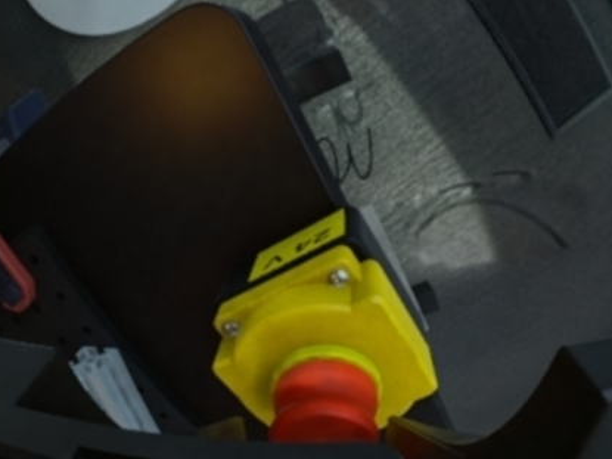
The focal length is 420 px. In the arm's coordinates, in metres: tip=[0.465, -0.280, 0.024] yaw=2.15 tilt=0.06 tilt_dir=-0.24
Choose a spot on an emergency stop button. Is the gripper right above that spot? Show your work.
Emergency stop button: at (356, 366)
Going straight down, the gripper lands at: (316, 410)
Gap right in the image ≈ 0.013 m
Gap up in the image ≈ 0.026 m
Image right, in the arm's axes = (cos(yaw), sin(yaw)) = (cos(2.15), sin(2.15)) = (-0.547, 0.837)
Image up, in the arm's axes = (-sin(yaw), cos(yaw)) = (-0.837, -0.547)
Move = gap right × image right + gap up × image up = 0.013 × (-0.547, 0.837) + 0.026 × (-0.837, -0.547) = (-0.029, -0.003) m
Goal = tip + move = (0.465, -0.280) + (-0.029, -0.003) = (0.436, -0.283) m
Distance to move = √((-0.029)² + (-0.003)²) = 0.029 m
Lined up (within 0.02 m)? 0.029 ≥ 0.02, so no
